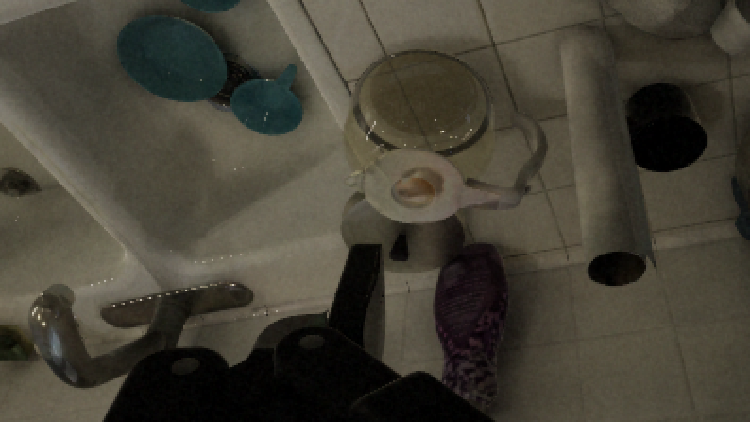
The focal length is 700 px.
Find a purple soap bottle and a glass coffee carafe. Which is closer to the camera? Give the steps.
Purple soap bottle: at (475, 309), depth ≈ 83.9 cm
Glass coffee carafe: at (427, 106), depth ≈ 63.7 cm
Comparison: 63.7 < 83.9
Closer: glass coffee carafe
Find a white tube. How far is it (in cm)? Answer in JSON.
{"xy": [614, 231], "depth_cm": 49.5}
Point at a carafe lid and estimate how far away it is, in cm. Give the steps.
Pixel: (418, 192)
Opposite edges: (346, 185), (471, 185)
Size in pixels = 471 − 346 = 125 px
True size ≈ 11.8 cm
Depth = focal length × true size ÷ size in pixels = 700 × 11.8 ÷ 125 = 66.1 cm
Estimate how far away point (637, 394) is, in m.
0.767
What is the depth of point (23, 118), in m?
0.837
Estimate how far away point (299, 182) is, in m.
1.030
